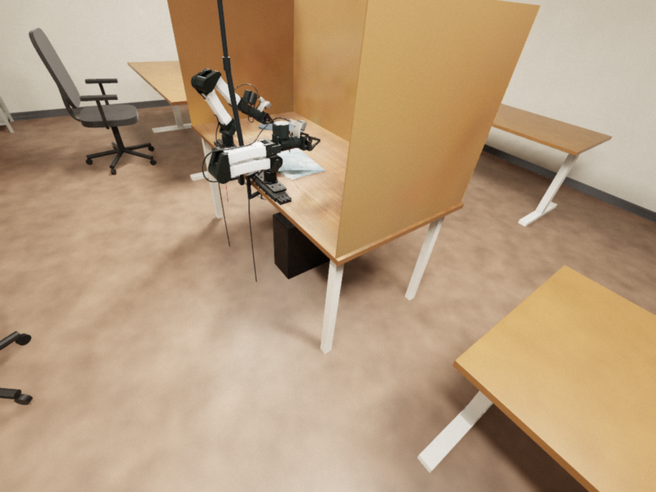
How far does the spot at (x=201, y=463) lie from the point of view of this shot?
Approx. 1.27 m.
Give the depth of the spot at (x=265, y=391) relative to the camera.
Approx. 1.51 m.
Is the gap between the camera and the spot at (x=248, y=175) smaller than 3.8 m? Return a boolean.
True
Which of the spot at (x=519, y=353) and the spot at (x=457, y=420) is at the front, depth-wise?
The spot at (x=519, y=353).
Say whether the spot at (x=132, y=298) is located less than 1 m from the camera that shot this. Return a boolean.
False
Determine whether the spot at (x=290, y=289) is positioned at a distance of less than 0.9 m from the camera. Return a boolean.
False
